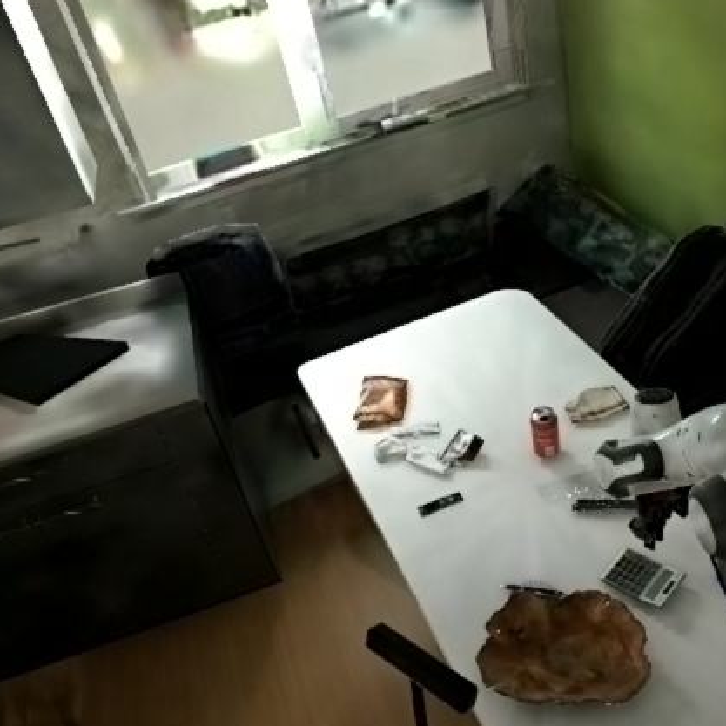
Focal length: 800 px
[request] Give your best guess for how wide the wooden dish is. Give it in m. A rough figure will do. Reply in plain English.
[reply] Width-wise, the wooden dish comes in at 0.2 meters.
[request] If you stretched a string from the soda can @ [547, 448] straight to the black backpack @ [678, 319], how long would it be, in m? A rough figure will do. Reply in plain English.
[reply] A straight line from the soda can @ [547, 448] to the black backpack @ [678, 319] would be 0.6 meters long.
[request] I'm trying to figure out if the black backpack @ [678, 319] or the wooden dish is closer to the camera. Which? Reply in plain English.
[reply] Measured from the camera, the closer of the black backpack @ [678, 319] and the wooden dish is the wooden dish.
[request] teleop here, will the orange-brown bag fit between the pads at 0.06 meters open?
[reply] nope
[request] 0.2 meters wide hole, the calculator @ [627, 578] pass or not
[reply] yep
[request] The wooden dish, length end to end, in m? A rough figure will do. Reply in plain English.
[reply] The span of the wooden dish along its longest direction is 0.3 meters.
